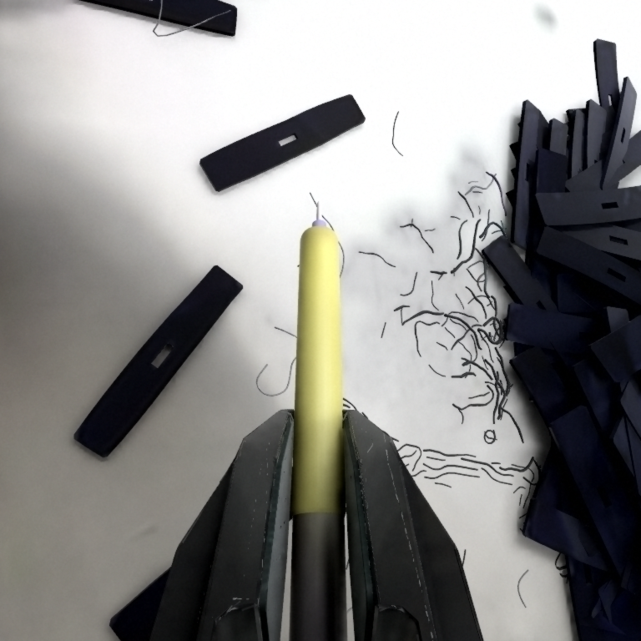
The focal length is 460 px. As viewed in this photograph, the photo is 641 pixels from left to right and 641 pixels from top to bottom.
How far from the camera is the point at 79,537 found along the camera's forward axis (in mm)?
184

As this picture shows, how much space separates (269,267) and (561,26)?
26.9cm

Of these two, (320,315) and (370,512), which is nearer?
(370,512)

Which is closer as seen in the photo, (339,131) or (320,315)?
(320,315)

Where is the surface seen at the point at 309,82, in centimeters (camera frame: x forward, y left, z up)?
(24.6, 0.6, 12.8)

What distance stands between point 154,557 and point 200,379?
0.07m

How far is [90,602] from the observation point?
0.595 ft

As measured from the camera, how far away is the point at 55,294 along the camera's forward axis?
0.20 m

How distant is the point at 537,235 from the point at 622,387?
0.309ft

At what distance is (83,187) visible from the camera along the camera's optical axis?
0.671ft

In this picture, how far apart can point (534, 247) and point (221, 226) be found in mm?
177

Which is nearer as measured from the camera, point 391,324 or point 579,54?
point 391,324

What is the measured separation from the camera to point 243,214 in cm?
22.4

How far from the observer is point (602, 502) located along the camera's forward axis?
9.41 inches

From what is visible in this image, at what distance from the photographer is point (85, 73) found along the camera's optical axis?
0.21 metres

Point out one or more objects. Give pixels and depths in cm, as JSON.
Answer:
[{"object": "black strip", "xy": [561, 212], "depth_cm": 26.6}]

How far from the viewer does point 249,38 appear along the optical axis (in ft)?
0.79

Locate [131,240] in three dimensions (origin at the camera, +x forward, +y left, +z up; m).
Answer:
(0.207, 0.085, 0.036)
